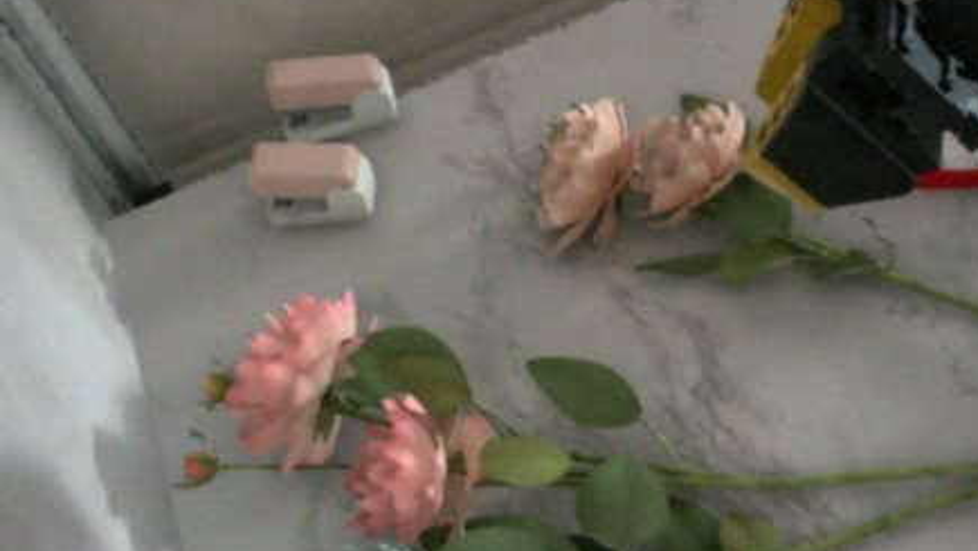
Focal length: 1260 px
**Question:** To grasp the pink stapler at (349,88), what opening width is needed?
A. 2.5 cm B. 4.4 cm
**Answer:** B

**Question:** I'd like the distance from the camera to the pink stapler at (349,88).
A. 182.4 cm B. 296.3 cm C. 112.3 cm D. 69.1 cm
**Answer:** D

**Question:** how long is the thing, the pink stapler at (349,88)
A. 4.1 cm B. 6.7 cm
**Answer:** B

